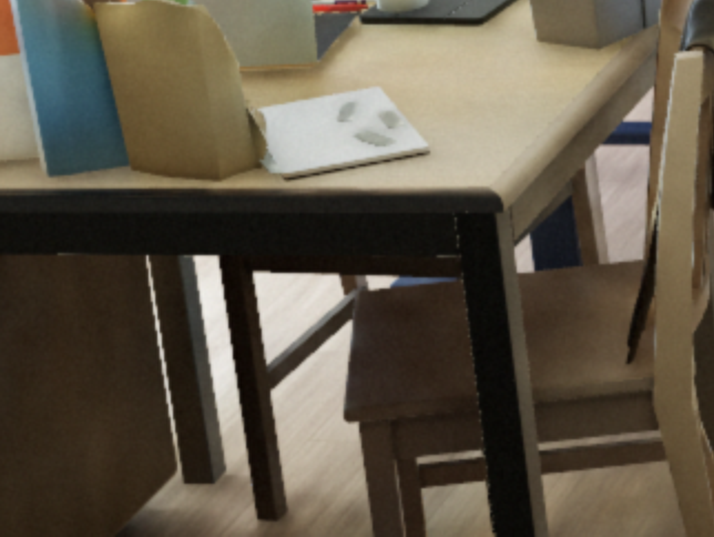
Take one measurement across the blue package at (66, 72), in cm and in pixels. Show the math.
Real size ≈ 10.2 cm
Opposite edges: (24, 80), (106, 65)
Size in the image = √((106 - 24)² + (80 - 65)²) = 83 px
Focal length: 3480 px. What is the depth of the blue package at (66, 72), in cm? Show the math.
Depth = focal length · real size / size in the image = 3480 · 10.2 / 83 = 427.7 cm
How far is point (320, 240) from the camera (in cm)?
420.1
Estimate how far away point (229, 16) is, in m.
4.659
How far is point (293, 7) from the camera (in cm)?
464.2
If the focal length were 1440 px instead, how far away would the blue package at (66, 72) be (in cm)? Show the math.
Depth = focal length · real size / size in the image = 1440 · 10.2 / 83 = 177.0 cm
